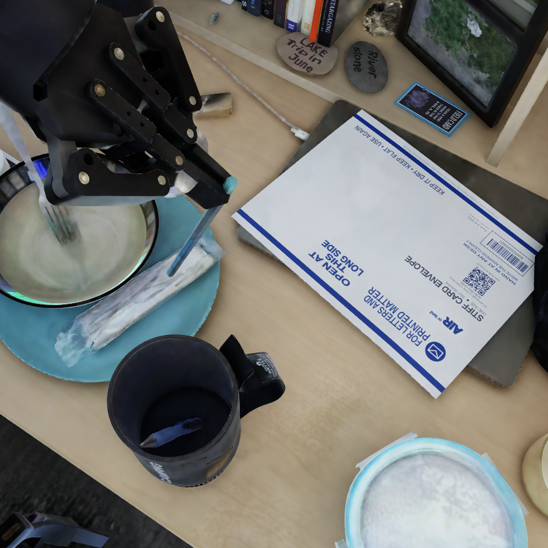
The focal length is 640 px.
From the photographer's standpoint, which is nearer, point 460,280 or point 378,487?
point 378,487

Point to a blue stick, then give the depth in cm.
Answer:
[209, 212], 40.2 cm

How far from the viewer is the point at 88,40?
0.314m

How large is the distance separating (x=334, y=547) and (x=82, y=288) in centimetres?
38.7

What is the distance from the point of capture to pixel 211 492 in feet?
2.109

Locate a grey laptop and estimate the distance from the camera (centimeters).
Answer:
(538, 217), 78.7 centimeters

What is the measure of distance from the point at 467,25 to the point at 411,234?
273mm

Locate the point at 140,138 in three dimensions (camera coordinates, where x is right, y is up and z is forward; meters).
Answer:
(-0.068, 0.069, 0.326)

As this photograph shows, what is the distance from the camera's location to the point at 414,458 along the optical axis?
1.946ft

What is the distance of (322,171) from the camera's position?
80.2cm

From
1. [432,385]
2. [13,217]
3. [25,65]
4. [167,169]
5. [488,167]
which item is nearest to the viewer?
[25,65]

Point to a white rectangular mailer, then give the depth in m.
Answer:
(395, 240), 0.758 m

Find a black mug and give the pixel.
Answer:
(180, 370)

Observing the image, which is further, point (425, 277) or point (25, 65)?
point (425, 277)

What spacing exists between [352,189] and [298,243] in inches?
4.05

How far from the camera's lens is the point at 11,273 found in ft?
2.308

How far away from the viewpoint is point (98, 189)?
0.305m

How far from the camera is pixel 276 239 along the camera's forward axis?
0.757 meters

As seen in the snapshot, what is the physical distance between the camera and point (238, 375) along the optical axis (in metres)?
0.521

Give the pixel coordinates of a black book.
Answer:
(338,14)

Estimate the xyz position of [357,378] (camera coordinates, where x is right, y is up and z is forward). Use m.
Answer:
(0.093, -0.116, 0.703)

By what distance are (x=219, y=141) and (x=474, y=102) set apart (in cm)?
34.2
